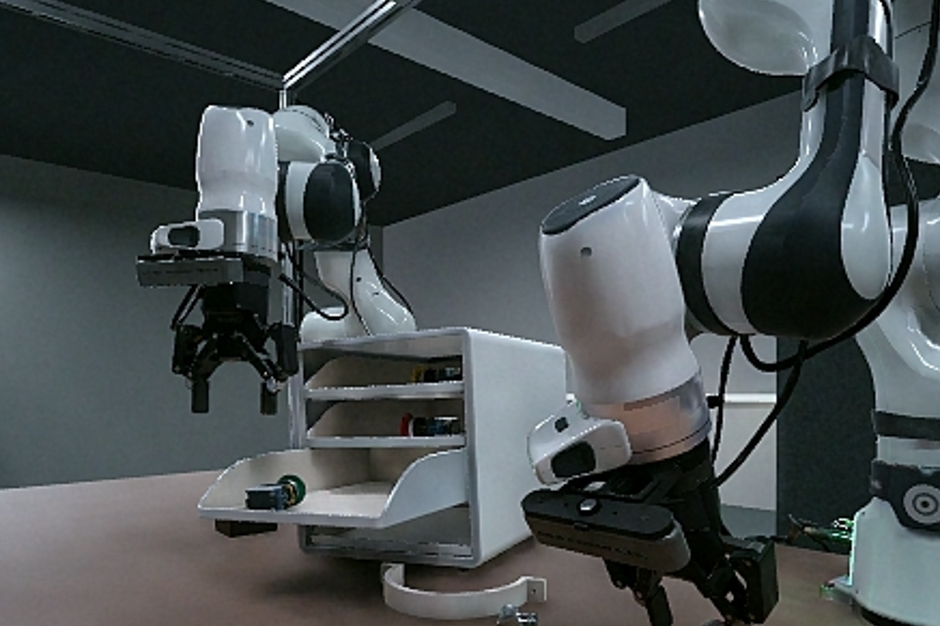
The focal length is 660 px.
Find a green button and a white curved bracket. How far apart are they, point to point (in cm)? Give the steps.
Green button: at (282, 495), depth ~ 75.3 cm
White curved bracket: at (403, 596), depth ~ 67.0 cm
Offset in the image plane ~ 17.5 cm
Depth offset = 75.3 - 67.0 = 8.3 cm
Total distance = sqrt(offset in the image plane**2 + depth offset**2) = sqrt(17.5**2 + 8.3**2) = 19.4 cm
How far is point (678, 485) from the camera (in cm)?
44.8
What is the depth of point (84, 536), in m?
1.039
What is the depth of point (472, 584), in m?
0.769
